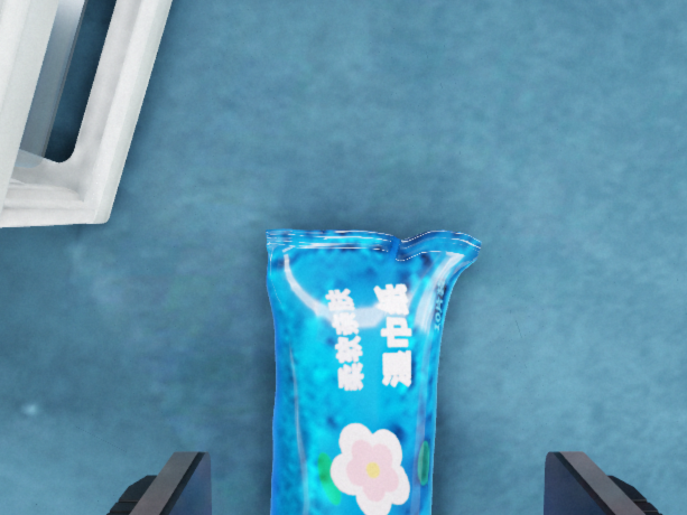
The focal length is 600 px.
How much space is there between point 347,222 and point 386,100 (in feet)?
0.14

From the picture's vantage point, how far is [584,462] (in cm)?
11.9

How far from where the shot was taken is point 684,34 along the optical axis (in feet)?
0.63

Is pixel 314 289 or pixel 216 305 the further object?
pixel 216 305

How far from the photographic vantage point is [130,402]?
0.20 meters

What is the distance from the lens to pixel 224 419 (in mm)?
203

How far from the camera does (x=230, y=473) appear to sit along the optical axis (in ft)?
0.67

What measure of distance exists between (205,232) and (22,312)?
0.220ft

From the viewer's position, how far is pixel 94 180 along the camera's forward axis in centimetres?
18.5

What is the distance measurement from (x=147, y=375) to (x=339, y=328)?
75 mm

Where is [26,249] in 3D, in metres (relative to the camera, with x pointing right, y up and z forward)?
(-0.105, 0.003, 0.199)

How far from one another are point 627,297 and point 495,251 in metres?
0.05

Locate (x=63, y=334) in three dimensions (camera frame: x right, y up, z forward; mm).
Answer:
(-94, -26, 201)

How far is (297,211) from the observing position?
198 millimetres

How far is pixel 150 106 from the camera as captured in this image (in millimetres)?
195

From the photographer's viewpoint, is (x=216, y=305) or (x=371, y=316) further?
(x=216, y=305)

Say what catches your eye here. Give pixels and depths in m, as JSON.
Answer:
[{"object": "blue wet wipes pack", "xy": [327, 298], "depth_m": 0.171}]
